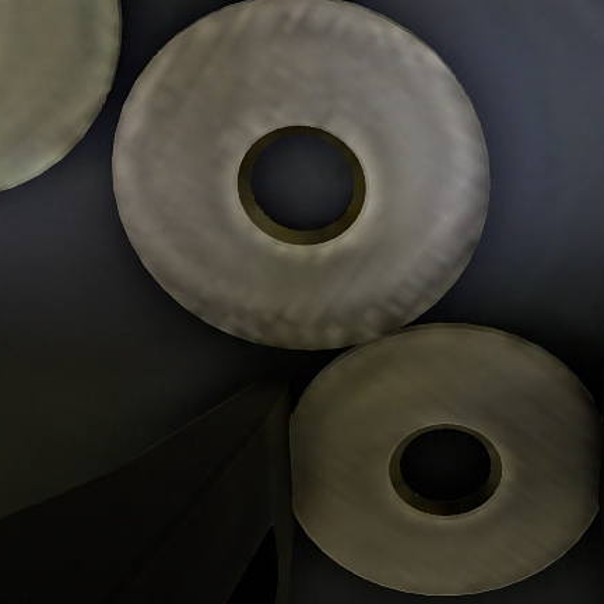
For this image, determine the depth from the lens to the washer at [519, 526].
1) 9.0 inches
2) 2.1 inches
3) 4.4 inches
3
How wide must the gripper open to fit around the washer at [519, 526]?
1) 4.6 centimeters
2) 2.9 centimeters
2
